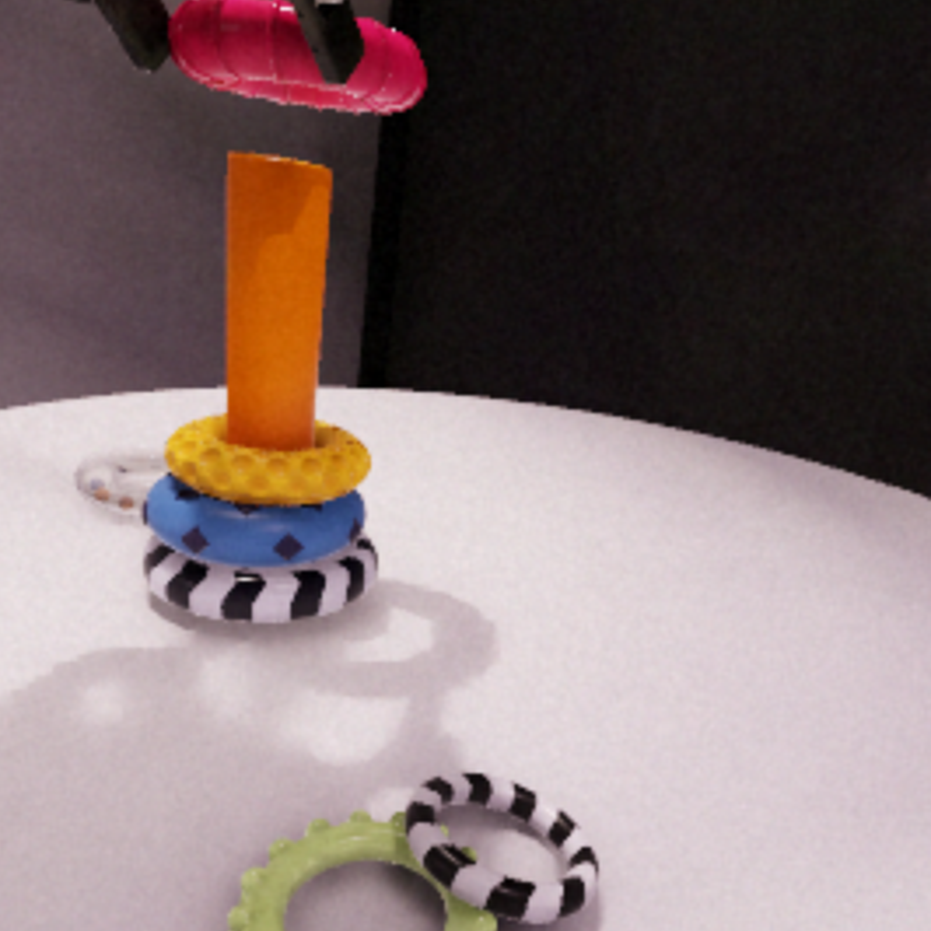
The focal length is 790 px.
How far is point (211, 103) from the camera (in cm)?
165.8
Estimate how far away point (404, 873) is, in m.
0.23
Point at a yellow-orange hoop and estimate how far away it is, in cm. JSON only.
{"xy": [201, 439], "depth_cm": 33.4}
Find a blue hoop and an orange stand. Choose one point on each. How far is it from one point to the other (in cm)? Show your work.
Blue hoop: pixel (264, 544), depth ≈ 32.8 cm
Orange stand: pixel (274, 414), depth ≈ 34.0 cm
Difference across the image ≈ 5.5 cm
Depth difference = 34.0 - 32.8 = 1.2 cm
Straight-line distance = √(difference across the image² + depth difference²) = √(5.5² + 1.2²) = 5.6 cm
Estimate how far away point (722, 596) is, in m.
0.47
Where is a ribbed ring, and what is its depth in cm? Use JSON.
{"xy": [260, 47], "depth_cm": 27.1}
